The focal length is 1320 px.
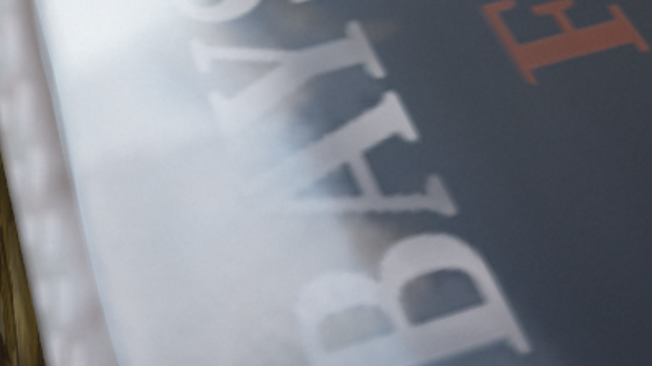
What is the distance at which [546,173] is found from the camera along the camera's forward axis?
7.6cm

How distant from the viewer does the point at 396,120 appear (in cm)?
7.9

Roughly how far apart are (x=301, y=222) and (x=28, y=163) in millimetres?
18

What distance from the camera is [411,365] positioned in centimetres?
6.7

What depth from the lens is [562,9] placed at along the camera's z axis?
8.5cm

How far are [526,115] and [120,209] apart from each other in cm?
2.5

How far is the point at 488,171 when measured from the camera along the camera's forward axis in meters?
0.076

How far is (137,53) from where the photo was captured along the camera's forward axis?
0.276 ft

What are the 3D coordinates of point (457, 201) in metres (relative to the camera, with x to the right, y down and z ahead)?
(0.007, 0.001, 0.075)

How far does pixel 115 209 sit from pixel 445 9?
1.01 inches

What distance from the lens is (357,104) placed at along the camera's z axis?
0.080 meters

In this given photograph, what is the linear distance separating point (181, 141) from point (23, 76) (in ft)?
0.041

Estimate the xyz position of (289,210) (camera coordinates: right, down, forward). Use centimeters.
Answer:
(-0.2, 0.2, 7.5)

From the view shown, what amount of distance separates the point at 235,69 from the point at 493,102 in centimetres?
1.6

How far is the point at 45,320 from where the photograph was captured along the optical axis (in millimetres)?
72

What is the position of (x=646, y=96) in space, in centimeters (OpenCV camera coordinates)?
(1.9, -0.5, 7.9)

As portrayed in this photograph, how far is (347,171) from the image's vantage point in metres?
0.077
